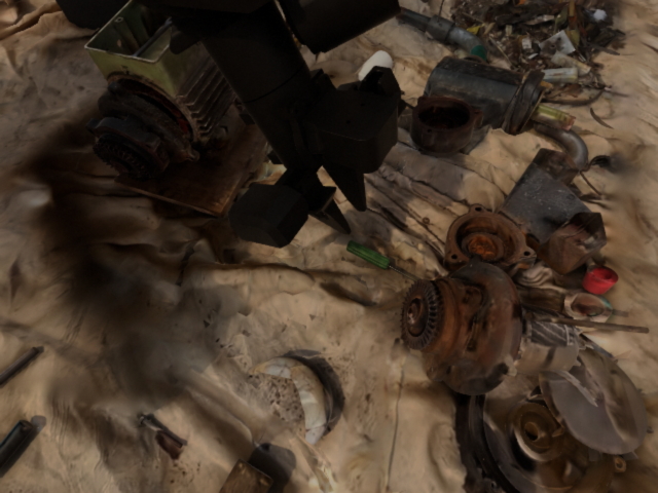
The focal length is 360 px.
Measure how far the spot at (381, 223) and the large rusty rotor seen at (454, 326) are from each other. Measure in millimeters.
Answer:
174mm
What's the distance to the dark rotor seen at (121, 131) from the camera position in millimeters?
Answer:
379mm
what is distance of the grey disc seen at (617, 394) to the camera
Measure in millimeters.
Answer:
319mm
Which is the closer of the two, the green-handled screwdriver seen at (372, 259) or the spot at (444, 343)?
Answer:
The spot at (444, 343)
